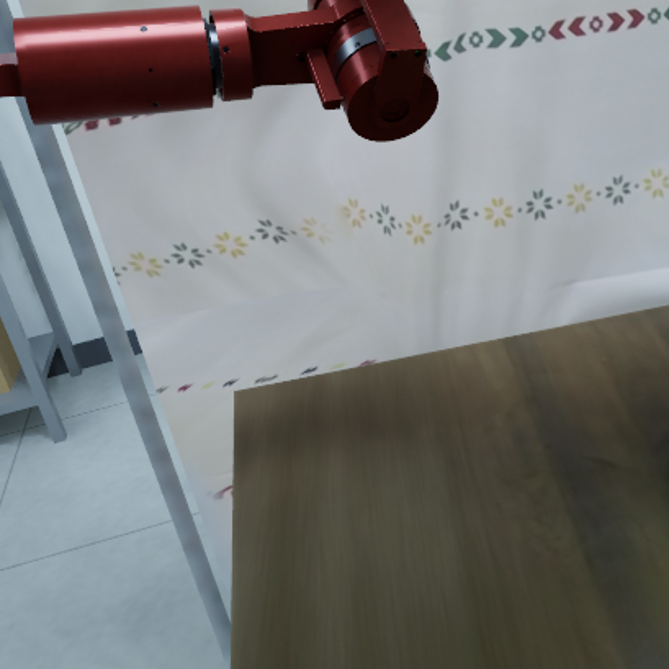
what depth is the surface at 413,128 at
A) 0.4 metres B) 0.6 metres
B) 0.6 metres
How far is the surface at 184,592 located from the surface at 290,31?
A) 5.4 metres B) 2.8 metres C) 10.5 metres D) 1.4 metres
D) 1.4 metres
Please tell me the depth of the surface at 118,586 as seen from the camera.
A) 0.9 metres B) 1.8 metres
B) 1.8 metres
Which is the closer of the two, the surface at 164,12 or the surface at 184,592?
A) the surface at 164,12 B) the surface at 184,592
A) the surface at 164,12
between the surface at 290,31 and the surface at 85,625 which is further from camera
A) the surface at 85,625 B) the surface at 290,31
A) the surface at 85,625
